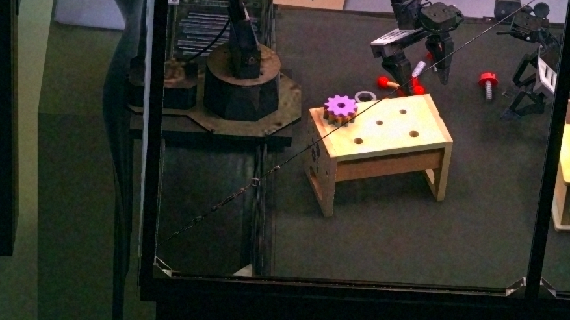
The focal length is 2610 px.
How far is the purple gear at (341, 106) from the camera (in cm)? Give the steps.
Actual span ≈ 5.3 cm
Edges: (324, 105), (357, 108)
Span in pixels = √((357 − 324)² + (108 − 105)²) = 33 px
Distance = focal length × actual span / span in pixels = 2610 × 5.3 / 33 = 419.2 cm
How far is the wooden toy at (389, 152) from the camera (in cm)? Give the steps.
Actual span ≈ 25.7 cm
Edges: (304, 165), (452, 144)
Span in pixels = √((452 − 304)² + (165 − 144)²) = 149 px
Distance = focal length × actual span / span in pixels = 2610 × 25.7 / 149 = 450.2 cm
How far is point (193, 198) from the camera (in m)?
4.254
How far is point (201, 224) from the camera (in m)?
4.205
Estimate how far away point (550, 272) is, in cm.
417.4
